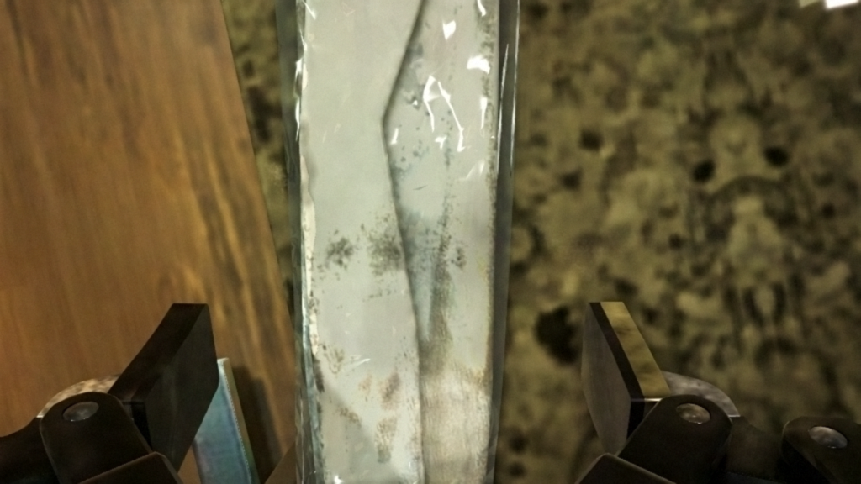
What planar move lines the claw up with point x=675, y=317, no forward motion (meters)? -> 0.067 metres right, 0.004 metres down.
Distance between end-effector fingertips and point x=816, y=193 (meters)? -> 0.105 metres.
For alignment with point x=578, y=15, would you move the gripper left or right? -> Right.
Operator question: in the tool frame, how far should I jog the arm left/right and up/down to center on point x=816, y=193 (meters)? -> 0.100 metres right, 0.026 metres up.
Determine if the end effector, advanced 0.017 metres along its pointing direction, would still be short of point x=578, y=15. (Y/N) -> Y.
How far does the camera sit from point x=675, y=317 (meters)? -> 0.172 metres.
